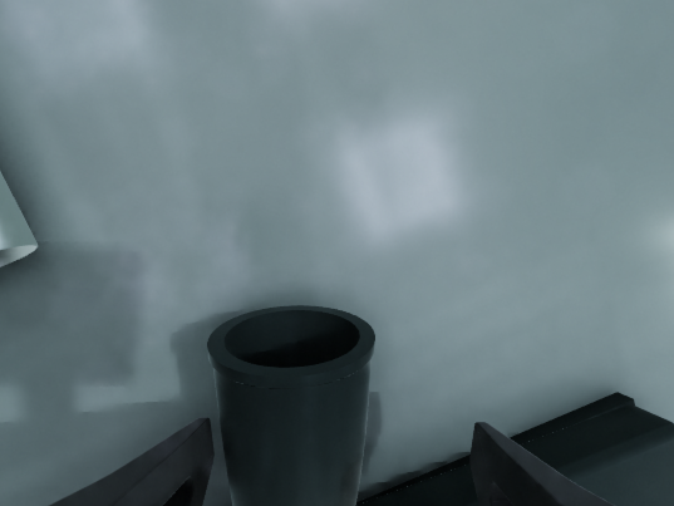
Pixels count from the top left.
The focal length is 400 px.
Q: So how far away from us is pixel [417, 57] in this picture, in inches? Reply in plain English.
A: In camera coordinates, pixel [417, 57] has a depth of 5.7 inches.
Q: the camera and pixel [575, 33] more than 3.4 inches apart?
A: Yes
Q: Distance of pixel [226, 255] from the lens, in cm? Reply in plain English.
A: From where the picture was taken, pixel [226, 255] is about 13.5 centimetres away.
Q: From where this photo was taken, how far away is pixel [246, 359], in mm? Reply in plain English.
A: In camera coordinates, pixel [246, 359] has a depth of 107 millimetres.
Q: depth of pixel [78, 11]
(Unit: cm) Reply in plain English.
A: Pixel [78, 11] has a depth from the camera of 12.4 centimetres.
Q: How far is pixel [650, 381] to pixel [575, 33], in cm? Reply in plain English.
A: Measured point to point, pixel [650, 381] and pixel [575, 33] are 14.7 centimetres apart.
